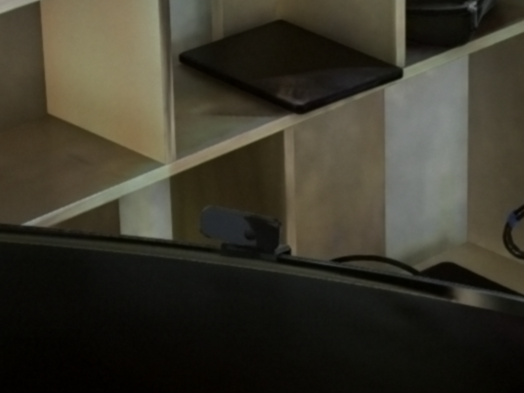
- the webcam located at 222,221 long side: 0.09 m
